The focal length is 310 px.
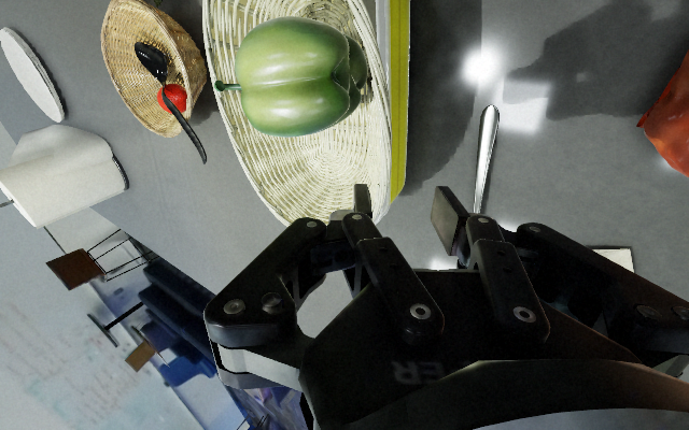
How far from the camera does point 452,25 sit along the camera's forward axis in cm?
24.1

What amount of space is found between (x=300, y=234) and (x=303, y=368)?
51mm

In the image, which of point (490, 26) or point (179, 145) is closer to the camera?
point (490, 26)

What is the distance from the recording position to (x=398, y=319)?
7.4cm

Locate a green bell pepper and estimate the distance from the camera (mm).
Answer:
(283, 61), 189 mm

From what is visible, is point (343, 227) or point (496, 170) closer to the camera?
point (343, 227)

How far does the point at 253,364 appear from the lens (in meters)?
0.082

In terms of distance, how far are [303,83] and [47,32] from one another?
83.1cm

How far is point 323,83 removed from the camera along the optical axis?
0.194m

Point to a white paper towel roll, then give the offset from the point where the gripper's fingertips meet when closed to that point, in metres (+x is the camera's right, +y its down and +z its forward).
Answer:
(86, 166), offset (-0.673, -0.113, 0.601)

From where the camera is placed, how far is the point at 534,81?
230 mm

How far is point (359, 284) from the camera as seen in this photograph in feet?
0.357

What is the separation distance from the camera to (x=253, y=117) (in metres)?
0.214

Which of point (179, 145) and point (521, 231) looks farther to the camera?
point (179, 145)

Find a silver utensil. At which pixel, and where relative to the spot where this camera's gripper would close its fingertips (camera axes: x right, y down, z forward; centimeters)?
(483, 163), offset (9.3, -3.6, 10.1)

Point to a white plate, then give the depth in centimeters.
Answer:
(46, 101), 87.9 centimeters

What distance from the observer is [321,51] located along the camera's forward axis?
184 millimetres

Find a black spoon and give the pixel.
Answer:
(155, 63)

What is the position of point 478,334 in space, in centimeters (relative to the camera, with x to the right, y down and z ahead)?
(3.4, 3.0, 7.8)

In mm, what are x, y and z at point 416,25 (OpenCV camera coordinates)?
(59, -156, 256)

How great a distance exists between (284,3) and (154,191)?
711mm

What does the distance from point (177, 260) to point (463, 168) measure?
966 millimetres
